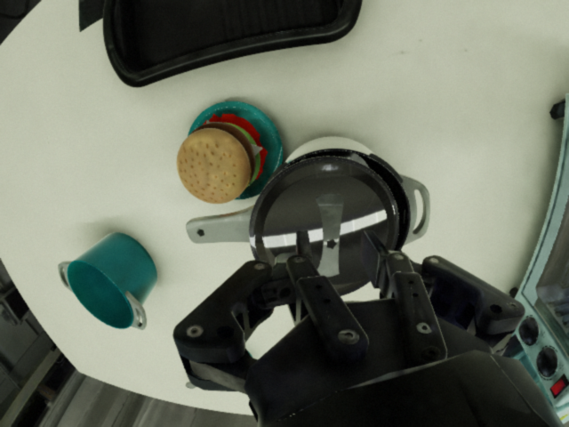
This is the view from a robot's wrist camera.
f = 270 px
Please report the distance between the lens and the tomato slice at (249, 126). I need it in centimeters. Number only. 22.6
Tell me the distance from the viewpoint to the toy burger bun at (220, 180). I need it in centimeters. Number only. 20.2
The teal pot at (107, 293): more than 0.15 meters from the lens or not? yes
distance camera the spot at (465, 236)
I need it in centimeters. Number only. 27.3
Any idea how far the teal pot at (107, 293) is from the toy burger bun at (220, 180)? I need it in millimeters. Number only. 300
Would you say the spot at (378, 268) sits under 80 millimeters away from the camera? no
